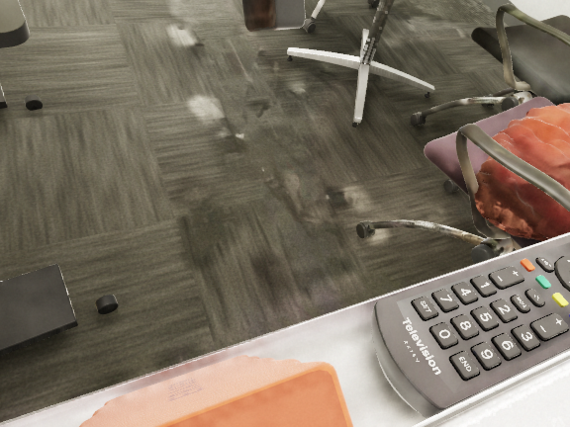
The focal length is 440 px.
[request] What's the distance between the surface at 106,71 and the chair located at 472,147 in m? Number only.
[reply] 1.32
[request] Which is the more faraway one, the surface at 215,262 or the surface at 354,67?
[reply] surface at 354,67
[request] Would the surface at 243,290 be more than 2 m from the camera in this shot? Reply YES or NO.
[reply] NO
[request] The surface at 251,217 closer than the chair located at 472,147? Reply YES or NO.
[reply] NO
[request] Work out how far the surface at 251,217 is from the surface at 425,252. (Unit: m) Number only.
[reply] 0.57
